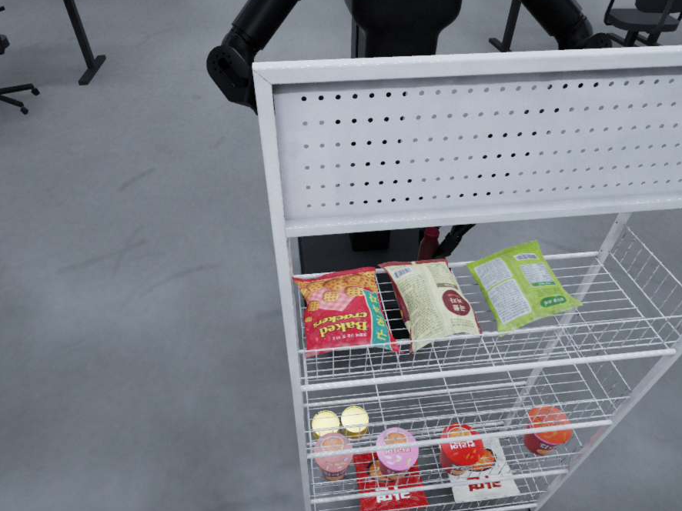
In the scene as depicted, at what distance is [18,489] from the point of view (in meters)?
1.425

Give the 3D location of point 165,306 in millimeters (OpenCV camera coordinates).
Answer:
(-780, 227, 1988)

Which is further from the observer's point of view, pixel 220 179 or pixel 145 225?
pixel 220 179

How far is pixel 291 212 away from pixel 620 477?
157.6 cm

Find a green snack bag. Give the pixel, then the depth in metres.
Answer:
[511,296], 0.826 metres

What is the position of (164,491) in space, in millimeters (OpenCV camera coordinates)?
(-562, 749, 1429)

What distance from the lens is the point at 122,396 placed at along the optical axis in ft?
5.464

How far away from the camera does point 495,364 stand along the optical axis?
5.887 feet

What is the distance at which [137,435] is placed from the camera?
5.111 feet

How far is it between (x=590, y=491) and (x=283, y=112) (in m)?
1.599

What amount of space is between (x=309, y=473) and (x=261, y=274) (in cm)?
95.3

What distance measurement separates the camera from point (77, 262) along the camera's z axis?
2185 mm

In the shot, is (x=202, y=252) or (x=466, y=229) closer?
(x=466, y=229)

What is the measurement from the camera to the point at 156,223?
2417mm

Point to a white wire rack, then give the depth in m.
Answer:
(567, 65), 0.412 m

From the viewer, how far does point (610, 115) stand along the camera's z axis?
47.2 cm

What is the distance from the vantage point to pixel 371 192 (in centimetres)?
49.8

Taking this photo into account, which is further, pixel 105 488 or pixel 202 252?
pixel 202 252

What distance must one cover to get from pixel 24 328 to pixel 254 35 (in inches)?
66.16
